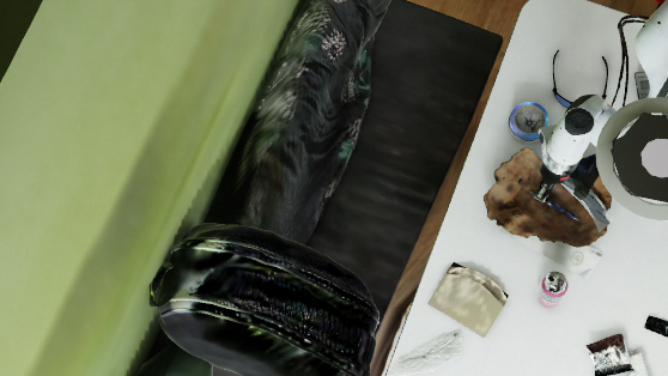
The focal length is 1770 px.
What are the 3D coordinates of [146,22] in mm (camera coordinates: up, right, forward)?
(301, -341, 3222)

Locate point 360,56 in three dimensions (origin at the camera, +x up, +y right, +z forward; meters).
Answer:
(0.352, 0.072, 4.750)

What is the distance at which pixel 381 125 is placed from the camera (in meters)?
4.714

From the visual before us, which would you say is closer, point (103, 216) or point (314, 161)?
point (103, 216)

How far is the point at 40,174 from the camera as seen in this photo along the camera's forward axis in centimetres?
292.7

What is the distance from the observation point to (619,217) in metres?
4.413

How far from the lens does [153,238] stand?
4.005 m

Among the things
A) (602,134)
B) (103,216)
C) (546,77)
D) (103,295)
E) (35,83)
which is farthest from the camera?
(546,77)

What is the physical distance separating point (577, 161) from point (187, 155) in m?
0.927

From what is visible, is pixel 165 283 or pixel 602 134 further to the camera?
pixel 165 283

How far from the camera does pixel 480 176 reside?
4.444m

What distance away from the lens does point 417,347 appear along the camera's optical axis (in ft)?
14.071

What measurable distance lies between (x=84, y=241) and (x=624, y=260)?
155.3 centimetres

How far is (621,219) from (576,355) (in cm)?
37.2

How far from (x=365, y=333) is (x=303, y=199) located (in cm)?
44.0

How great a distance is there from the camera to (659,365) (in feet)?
14.058

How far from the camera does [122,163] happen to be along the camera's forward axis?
3.451 metres
